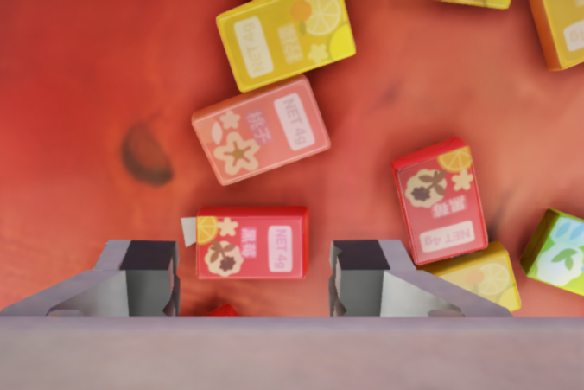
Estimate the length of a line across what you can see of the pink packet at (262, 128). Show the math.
Real span: about 2.6 cm
Opposite edges: (203, 150), (318, 109)
Span in the image = sqrt((318 - 203)^2 + (150 - 109)^2) = 122 px
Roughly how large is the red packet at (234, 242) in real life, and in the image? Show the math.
Real span: about 2.9 cm
Opposite edges: (184, 242), (308, 242)
Span in the image = 308 - 184 = 124 px
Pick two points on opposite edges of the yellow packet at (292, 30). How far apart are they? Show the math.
Real span: about 2.5 cm
Opposite edges: (226, 53), (347, 13)
Span in the image = sqrt((347 - 226)^2 + (53 - 13)^2) = 127 px
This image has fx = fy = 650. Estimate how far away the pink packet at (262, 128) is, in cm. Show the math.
Distance = focal length * real span / span in the image = 650 * 2.6 / 122 = 13.9 cm
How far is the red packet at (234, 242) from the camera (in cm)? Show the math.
Distance = focal length * real span / span in the image = 650 * 2.9 / 124 = 15.2 cm
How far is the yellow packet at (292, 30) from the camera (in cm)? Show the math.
Distance = focal length * real span / span in the image = 650 * 2.5 / 127 = 12.8 cm
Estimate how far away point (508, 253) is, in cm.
15.6
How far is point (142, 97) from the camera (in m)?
0.142
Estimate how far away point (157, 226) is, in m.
0.153
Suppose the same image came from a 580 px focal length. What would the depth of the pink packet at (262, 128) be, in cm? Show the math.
Distance = focal length * real span / span in the image = 580 * 2.6 / 122 = 12.4 cm
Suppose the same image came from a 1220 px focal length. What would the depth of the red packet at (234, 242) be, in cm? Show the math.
Distance = focal length * real span / span in the image = 1220 * 2.9 / 124 = 28.5 cm
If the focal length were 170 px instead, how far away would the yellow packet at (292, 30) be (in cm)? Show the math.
Distance = focal length * real span / span in the image = 170 * 2.5 / 127 = 3.3 cm
